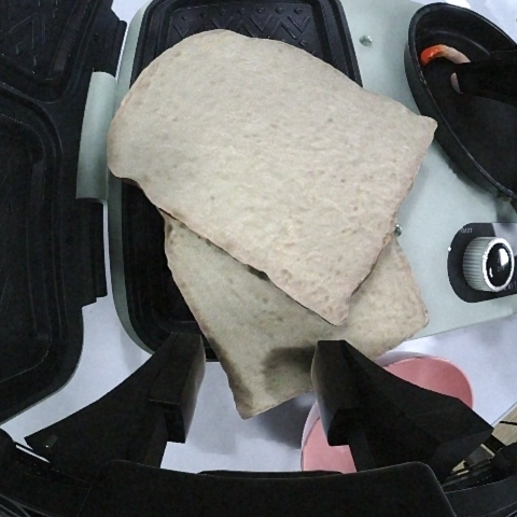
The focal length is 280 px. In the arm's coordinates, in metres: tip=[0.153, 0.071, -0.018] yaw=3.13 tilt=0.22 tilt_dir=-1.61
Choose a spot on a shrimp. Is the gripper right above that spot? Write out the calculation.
Shrimp: pixel (429, 56)
Where the gripper would land: (258, 350)
Error right in the image ≈ 0.105 m
Error up in the image ≈ 0.184 m
Image right, in the arm's axes = (cos(yaw), sin(yaw)) = (cos(3.13), sin(3.13)) = (-1.000, 0.012)
Image up, in the arm's axes = (-sin(yaw), cos(yaw)) = (-0.012, -1.000)
Move = error right × image right + error up × image up = 0.105 × (-1.000, 0.012) + 0.184 × (-0.012, -1.000) = (-0.107, -0.183) m
Target = tip + move = (0.153, 0.071) + (-0.107, -0.183) = (0.046, -0.112) m
Length of the move = √((-0.107)² + (-0.183)²) = 0.212 m
Lined up (within 0.02 m)? 0.212 ≥ 0.02, so no
